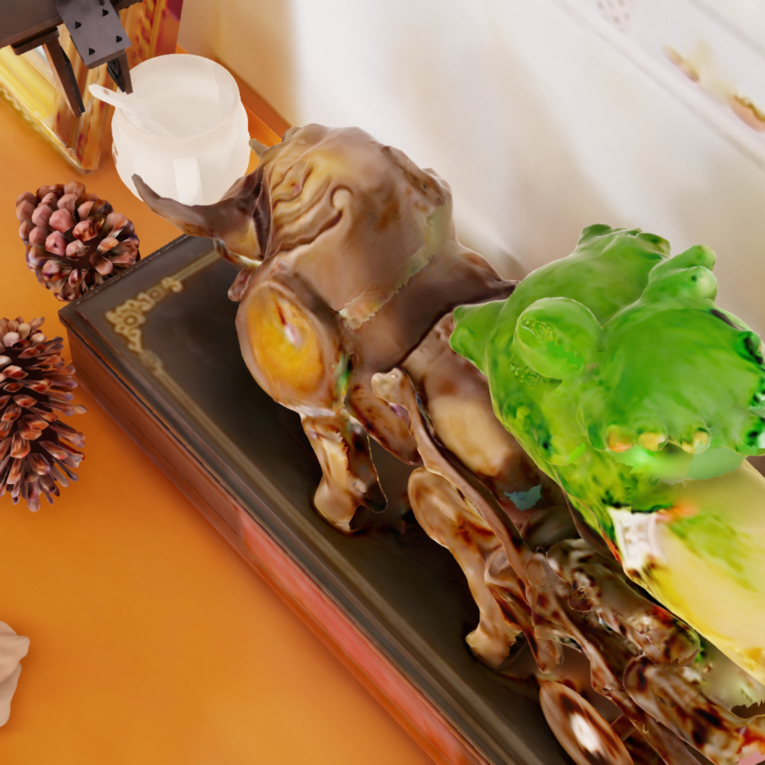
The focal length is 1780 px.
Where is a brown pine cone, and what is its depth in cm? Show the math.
Location: (36, 442)
Opposite edges: (43, 316), (43, 491)
Apparent size = 491 − 316 = 175 px
Physical size ≈ 10.5 cm
Distance = focal length × physical size / apparent size = 1780 × 10.5 / 175 = 106.8 cm
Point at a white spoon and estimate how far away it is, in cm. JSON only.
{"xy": [94, 90], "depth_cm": 109.1}
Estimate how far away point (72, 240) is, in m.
1.06
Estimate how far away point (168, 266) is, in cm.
105.2
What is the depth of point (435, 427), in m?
0.87
